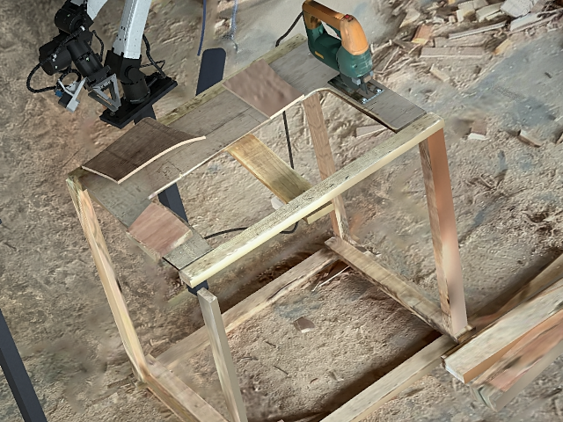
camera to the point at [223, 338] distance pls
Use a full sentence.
From the look of it, the point at [223, 338] is 12.6 ft from the camera.
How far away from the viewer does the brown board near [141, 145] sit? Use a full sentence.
The camera's distance to the brown board near [141, 145] comes out to 13.6 ft.
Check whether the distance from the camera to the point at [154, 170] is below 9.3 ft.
no
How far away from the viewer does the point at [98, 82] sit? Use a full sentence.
Looking through the camera, the point at [98, 82] is about 13.6 ft away.
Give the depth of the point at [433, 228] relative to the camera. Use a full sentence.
Along the camera's viewing axis, the point at [433, 228] is 13.9 ft out.
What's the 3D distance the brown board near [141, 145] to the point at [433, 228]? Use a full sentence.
Taking depth into account, the brown board near [141, 145] and the point at [433, 228] are 2.5 ft apart.
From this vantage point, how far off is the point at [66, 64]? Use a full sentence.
The distance from the camera to the point at [66, 64] is 13.7 ft.
